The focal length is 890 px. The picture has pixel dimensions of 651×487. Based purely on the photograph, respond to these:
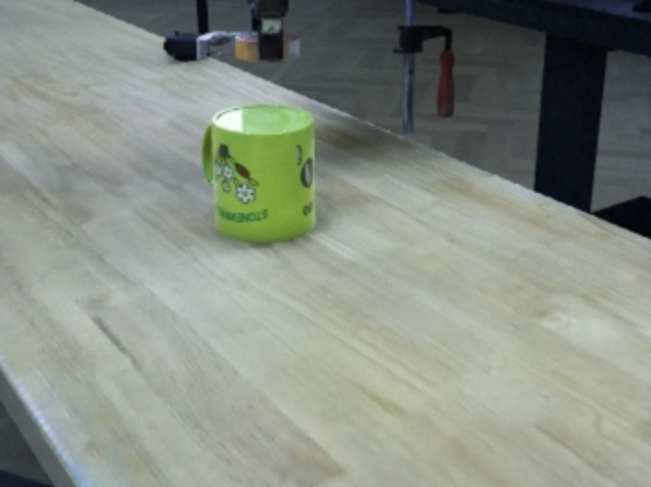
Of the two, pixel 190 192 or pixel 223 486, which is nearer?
pixel 223 486

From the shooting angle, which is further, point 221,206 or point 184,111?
point 184,111

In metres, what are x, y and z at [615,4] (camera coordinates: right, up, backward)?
(0.341, 0.282, -1.029)

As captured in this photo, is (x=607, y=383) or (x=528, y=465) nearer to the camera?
(x=528, y=465)

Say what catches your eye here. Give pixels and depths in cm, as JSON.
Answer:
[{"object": "green mug", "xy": [273, 149], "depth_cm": 70.7}]

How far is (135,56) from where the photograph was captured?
4.477 ft

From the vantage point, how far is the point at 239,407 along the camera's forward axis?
0.529 meters

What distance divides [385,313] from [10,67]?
874 millimetres

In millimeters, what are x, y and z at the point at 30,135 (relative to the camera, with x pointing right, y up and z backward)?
(-326, 120, -1004)

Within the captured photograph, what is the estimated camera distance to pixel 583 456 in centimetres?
48.3

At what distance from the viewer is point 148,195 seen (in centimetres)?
83.9

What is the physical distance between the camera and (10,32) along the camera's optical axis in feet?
4.969

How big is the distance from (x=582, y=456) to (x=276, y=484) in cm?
16.8

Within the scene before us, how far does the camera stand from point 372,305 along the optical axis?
0.642 metres

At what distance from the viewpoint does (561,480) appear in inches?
18.31

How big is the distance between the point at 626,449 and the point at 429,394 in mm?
119

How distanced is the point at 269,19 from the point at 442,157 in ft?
0.882

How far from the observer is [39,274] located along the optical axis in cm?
68.9
